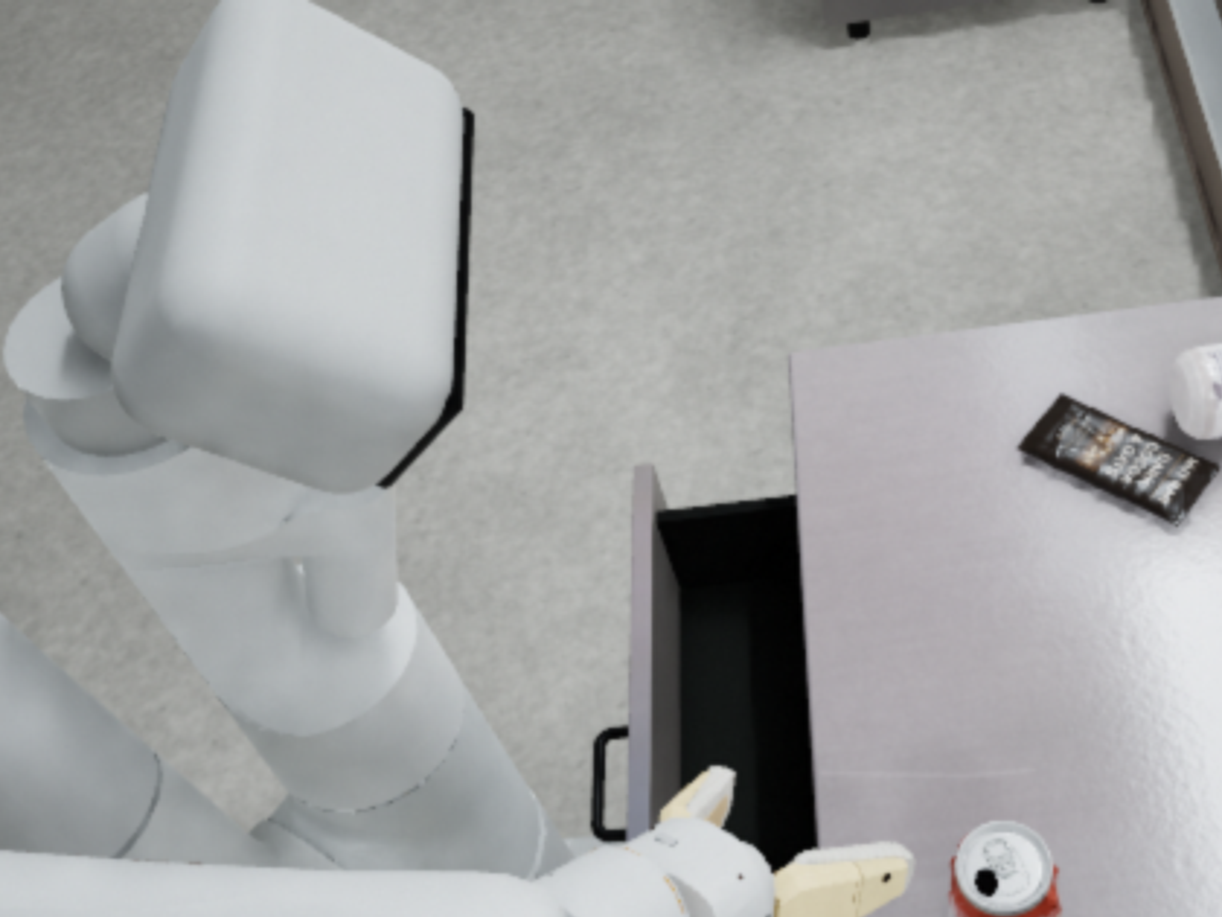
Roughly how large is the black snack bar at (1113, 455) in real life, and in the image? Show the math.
True size ≈ 13.0 cm
Endpoints: (1039, 421), (1198, 495)
Size in the image = √((1198 − 1039)² + (495 − 421)²) = 175 px
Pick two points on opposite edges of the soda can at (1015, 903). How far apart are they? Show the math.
True size ≈ 6.2 cm
Endpoints: (948, 903), (1061, 903)
Size in the image = 1061 − 948 = 113 px
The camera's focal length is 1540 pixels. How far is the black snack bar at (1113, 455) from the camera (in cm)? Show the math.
Depth = focal length × true size ÷ size in the image = 1540 × 13.0 ÷ 175 = 114.4 cm
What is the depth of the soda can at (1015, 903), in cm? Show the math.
Depth = focal length × true size ÷ size in the image = 1540 × 6.2 ÷ 113 = 84.5 cm
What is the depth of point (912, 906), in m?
0.954
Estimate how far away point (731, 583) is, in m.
1.406
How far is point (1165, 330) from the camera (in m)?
1.194
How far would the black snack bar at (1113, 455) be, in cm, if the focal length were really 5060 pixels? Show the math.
Depth = focal length × true size ÷ size in the image = 5060 × 13.0 ÷ 175 = 375.9 cm
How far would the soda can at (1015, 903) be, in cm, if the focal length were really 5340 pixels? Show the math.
Depth = focal length × true size ÷ size in the image = 5340 × 6.2 ÷ 113 = 293.0 cm
